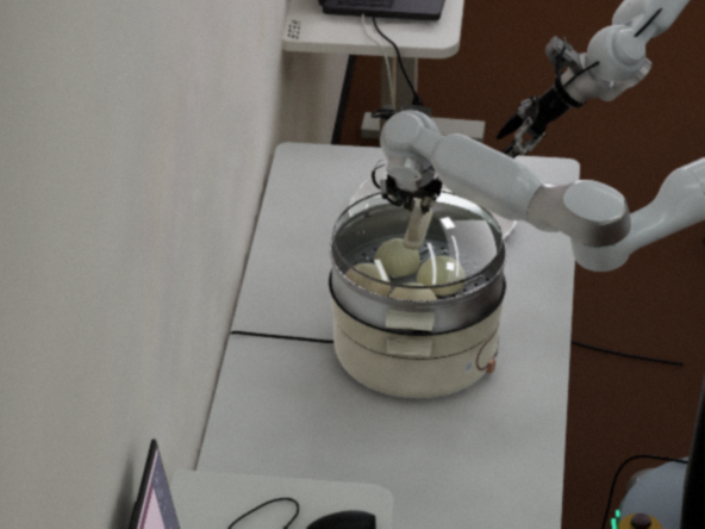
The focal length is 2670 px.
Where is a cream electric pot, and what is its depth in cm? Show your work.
Position in the image: (481, 356)
Endpoints: (338, 357), (495, 361)
Apparent span = sqrt((495 - 338)**2 + (361 - 357)**2) = 157 px
Physical span ~ 26.8 cm
Depth = focal length * physical span / apparent span = 2670 * 26.8 / 157 = 455.8 cm
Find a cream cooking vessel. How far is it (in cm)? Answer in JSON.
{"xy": [351, 328], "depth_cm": 449.4}
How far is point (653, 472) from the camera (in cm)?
498.2
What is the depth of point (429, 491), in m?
4.33
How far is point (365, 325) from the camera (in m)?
4.46
